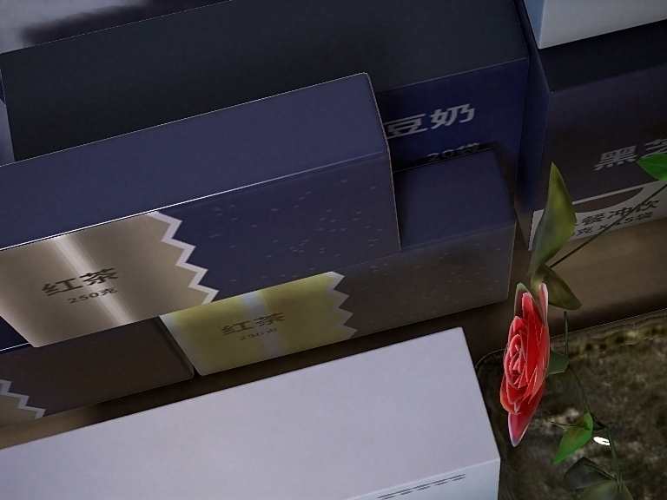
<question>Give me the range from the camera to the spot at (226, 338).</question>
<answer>94.2 centimeters</answer>
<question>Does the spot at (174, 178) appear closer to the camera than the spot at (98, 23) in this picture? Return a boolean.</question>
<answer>true</answer>
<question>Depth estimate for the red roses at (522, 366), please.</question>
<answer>67.5 centimeters</answer>
